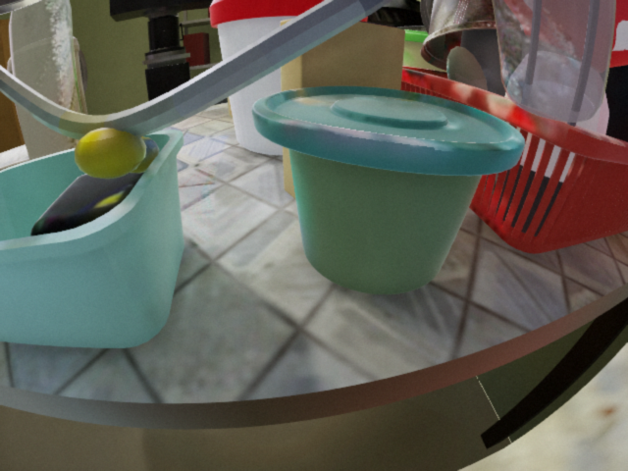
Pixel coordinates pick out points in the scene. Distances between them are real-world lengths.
est. distance the spot at pixel 22,99 to the spot at pixel 151,171 ... 10.5 centimeters
distance from camera to the thin curved strip at 225,84 ... 8.9 centimeters
camera proximity the spot at pixel 158,61 vs the round tub lid at 369,121 ... The round tub lid at 369,121
proximity winner the spot at pixel 151,171 vs the spot at pixel 26,212 ... The spot at pixel 151,171
the spot at pixel 431,73 farther than the spot at pixel 394,230 by ... 19.9 centimeters
direct distance the round tub lid at 369,121–the thin curved strip at 225,84 ... 5.6 centimeters
Distance (the spot at pixel 431,73, the spot at pixel 458,137) ... 27.9 centimeters
the spot at pixel 458,137 camera range ... 10.4 centimeters
